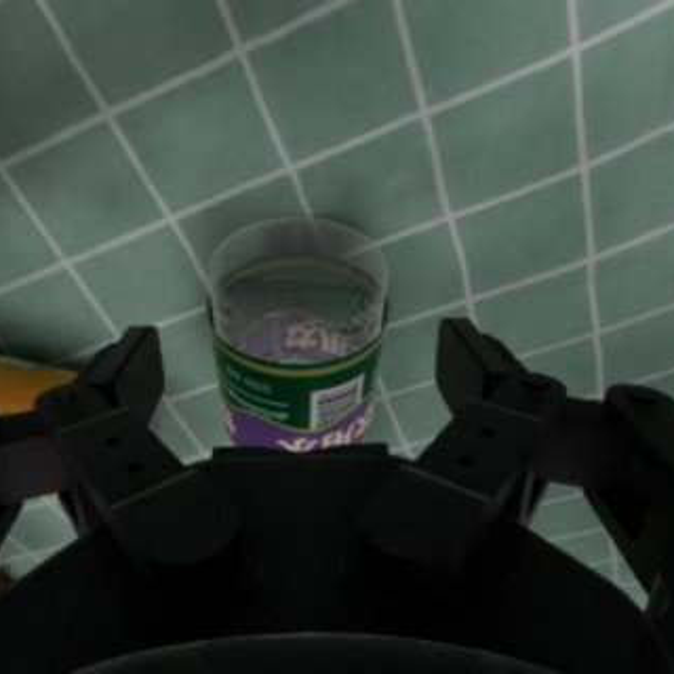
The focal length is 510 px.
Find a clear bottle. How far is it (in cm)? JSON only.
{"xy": [295, 335], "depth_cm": 14.2}
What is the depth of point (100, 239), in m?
0.19
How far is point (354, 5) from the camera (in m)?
0.15
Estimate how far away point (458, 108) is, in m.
0.17
